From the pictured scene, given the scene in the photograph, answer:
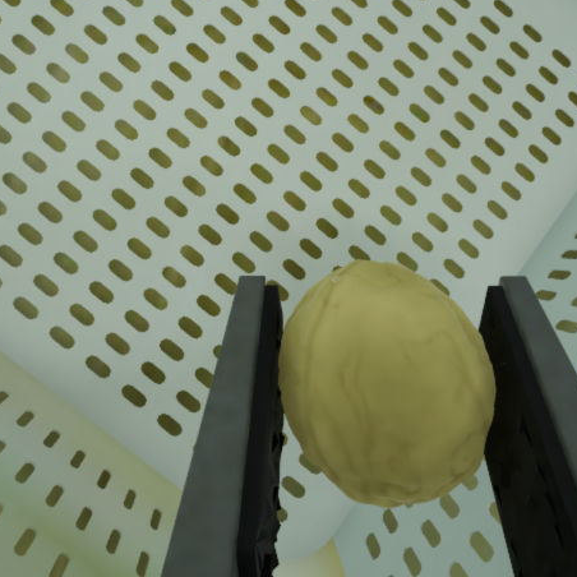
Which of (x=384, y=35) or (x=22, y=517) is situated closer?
(x=22, y=517)

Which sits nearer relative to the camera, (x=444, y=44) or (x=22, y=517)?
(x=22, y=517)

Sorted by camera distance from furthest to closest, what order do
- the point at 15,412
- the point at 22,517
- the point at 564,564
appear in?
the point at 15,412 → the point at 22,517 → the point at 564,564

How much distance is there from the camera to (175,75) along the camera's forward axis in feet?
0.600

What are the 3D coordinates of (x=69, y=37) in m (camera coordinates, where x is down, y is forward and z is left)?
(-0.070, 0.180, 0.061)

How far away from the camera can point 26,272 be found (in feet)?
0.572

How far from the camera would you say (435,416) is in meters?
0.082

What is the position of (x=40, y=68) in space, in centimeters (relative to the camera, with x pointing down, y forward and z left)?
(-6.1, 17.9, 6.8)

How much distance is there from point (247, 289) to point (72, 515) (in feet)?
0.239

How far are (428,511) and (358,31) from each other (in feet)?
0.442

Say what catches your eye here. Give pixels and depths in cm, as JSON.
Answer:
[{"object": "walnut", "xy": [415, 402], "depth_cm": 8.1}]

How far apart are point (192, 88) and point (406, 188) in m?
0.068

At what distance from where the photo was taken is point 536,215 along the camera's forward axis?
0.192m

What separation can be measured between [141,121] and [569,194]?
12.9 centimetres

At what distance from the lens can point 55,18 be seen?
180 mm

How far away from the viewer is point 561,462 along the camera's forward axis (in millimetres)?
73

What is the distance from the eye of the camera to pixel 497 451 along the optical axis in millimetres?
95

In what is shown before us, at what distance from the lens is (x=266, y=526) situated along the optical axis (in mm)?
78
